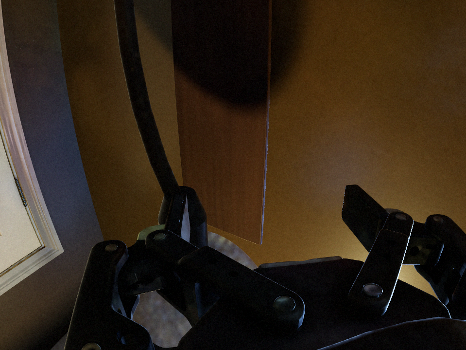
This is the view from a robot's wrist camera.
Input: Are you pointing at the point at x=266, y=126 closely enough that the miss is under 30 millimetres?
A) No
B) Yes
Output: A
Input: Break down the path from the hand to the point at x=291, y=52 into its three gripper-frame parts.
A) left by 97 millimetres, up by 89 millimetres, forward by 312 millimetres
B) left by 97 millimetres, down by 89 millimetres, forward by 312 millimetres
C) right by 97 millimetres, up by 89 millimetres, forward by 312 millimetres
D) right by 97 millimetres, down by 89 millimetres, forward by 312 millimetres
Output: C
Input: tcp to the point at x=241, y=5 along the approach axis, how far
A) 203 millimetres
B) 120 millimetres
C) 344 millimetres
D) 71 millimetres
Output: C
Input: The point at x=266, y=126 — how far ahead of the fingertips along the approach axis?
A) 339 millimetres
B) 81 millimetres
C) 130 millimetres
D) 210 millimetres
Output: A
